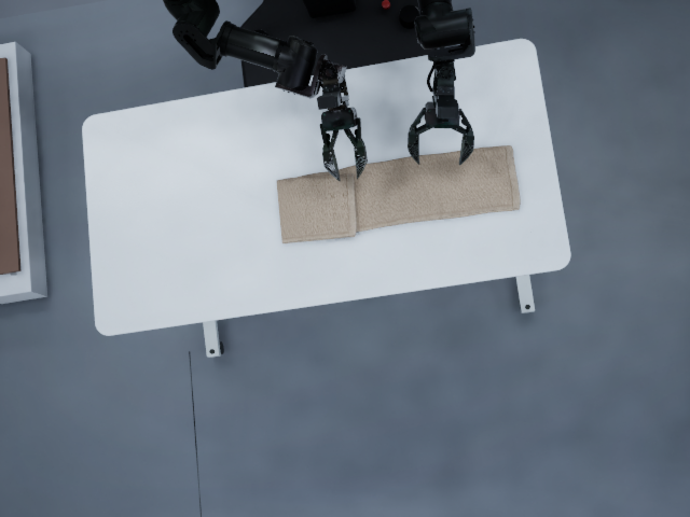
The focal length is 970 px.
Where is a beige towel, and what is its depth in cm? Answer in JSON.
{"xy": [301, 206], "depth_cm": 242.2}
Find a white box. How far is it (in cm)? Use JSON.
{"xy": [32, 266], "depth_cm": 326.2}
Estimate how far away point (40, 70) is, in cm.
350.1
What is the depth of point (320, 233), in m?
2.401
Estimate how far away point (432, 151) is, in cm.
240.3
